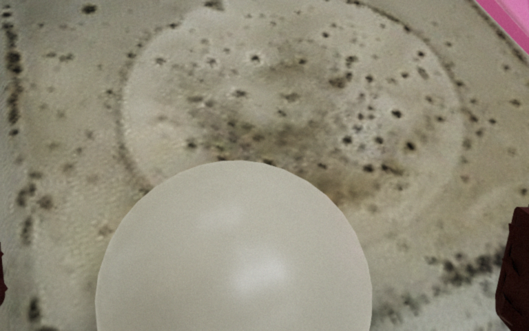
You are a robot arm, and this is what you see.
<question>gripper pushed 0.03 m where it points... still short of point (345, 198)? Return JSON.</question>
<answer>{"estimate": true}</answer>
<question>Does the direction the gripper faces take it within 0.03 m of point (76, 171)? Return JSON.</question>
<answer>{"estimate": false}</answer>
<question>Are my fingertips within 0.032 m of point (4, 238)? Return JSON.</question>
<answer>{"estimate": false}</answer>
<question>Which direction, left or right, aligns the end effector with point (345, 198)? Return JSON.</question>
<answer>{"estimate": "right"}</answer>
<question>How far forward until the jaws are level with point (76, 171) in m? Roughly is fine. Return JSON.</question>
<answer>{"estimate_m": 0.06}</answer>
